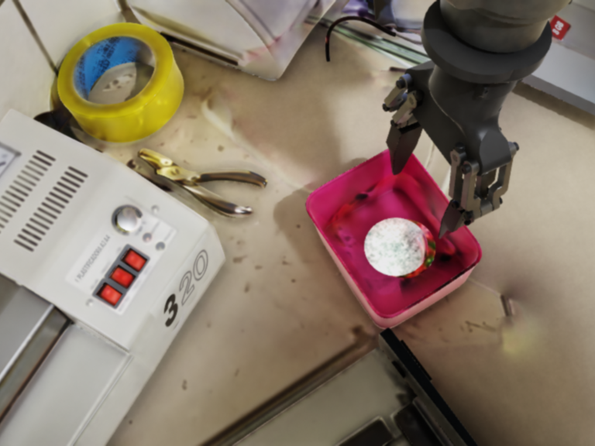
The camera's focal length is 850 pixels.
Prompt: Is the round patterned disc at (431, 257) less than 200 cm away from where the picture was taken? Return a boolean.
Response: True

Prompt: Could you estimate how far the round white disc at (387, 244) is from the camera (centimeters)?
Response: 71 cm.

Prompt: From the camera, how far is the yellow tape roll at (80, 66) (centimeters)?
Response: 80 cm.

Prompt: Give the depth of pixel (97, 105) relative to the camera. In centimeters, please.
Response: 76 cm.

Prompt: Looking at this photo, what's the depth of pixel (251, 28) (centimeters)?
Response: 75 cm.

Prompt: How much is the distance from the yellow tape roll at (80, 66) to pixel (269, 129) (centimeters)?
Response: 19 cm.

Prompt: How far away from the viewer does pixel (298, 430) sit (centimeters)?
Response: 64 cm.

